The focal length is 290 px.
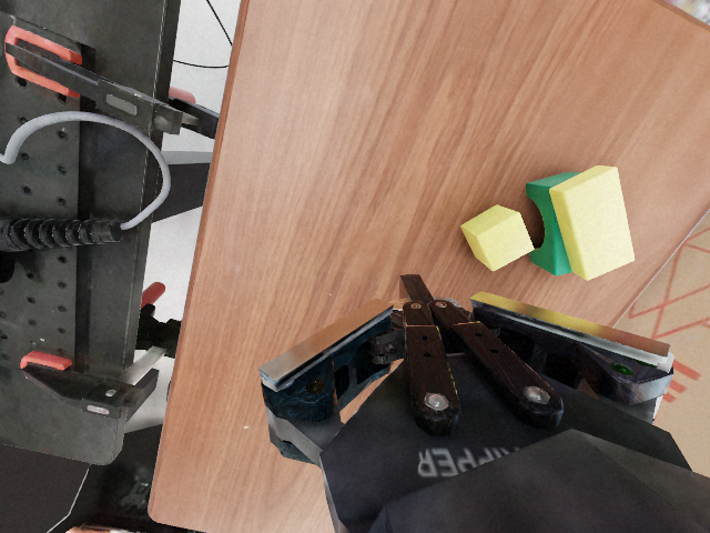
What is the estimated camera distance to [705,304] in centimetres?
23.0

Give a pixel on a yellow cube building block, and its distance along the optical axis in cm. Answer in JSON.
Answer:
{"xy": [498, 237], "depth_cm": 18.0}

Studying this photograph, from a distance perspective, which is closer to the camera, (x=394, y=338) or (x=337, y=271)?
(x=394, y=338)

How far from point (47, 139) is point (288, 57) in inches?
7.52

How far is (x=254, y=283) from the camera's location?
0.733ft

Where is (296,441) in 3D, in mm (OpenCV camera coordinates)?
(-17, 51, 84)

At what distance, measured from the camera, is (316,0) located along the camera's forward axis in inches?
6.33

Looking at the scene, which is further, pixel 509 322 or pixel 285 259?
pixel 285 259

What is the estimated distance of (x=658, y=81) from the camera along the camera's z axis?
0.577 ft

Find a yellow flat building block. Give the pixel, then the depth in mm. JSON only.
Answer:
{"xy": [582, 194], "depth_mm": 156}

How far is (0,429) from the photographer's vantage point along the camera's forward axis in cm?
32.8

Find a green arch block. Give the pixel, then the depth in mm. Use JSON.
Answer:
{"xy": [550, 252], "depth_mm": 188}

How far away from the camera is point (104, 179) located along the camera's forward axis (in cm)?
22.9

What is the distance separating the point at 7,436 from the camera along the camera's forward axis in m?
0.332

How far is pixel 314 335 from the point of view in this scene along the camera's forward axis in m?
0.102

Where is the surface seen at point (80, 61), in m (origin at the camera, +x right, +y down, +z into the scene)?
(-0.180, -0.134, 0.188)

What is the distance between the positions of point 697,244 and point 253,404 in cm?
40.9

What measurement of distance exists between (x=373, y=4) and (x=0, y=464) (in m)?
1.130

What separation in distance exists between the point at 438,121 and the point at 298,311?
0.559ft

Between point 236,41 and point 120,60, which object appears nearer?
point 236,41
